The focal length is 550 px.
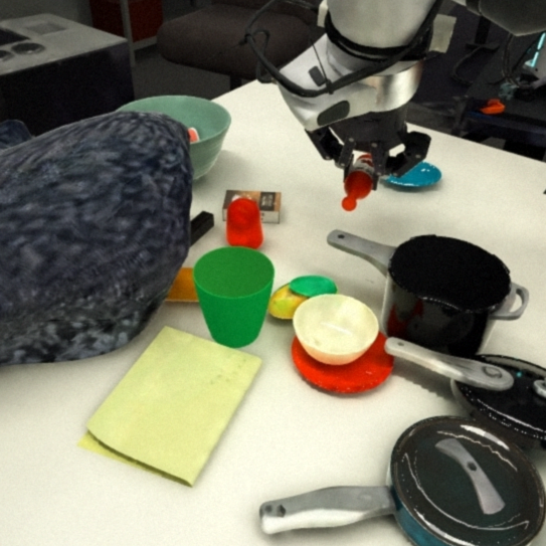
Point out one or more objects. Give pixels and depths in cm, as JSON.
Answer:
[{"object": "frying pan", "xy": [380, 501], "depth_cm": 40.7}, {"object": "light yellow cloth", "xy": [160, 439], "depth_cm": 45.9}, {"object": "red toy ketchup bottle", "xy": [364, 176], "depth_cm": 64.3}, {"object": "green cup", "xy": [233, 288], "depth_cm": 57.4}, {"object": "black pot lid", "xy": [508, 401], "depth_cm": 45.8}]

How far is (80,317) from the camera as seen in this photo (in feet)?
1.642

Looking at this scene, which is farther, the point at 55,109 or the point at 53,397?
the point at 55,109

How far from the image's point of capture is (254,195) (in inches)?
29.14

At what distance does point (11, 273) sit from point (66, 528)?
0.199 m

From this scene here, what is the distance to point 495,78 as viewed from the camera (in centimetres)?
113.1

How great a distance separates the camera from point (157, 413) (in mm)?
479

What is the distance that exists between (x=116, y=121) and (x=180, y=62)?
173.4 centimetres

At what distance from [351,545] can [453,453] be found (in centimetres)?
10.1

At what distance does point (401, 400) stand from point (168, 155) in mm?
310

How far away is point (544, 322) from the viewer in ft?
1.944

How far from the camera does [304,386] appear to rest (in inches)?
20.36

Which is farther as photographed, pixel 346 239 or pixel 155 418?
pixel 346 239

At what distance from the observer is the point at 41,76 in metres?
2.167

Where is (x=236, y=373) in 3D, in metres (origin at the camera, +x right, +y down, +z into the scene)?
(-0.034, 0.093, 0.516)

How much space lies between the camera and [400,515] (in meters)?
0.406

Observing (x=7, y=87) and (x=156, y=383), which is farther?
(x=7, y=87)

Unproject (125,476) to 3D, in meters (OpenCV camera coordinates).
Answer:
(-0.117, 0.161, 0.444)
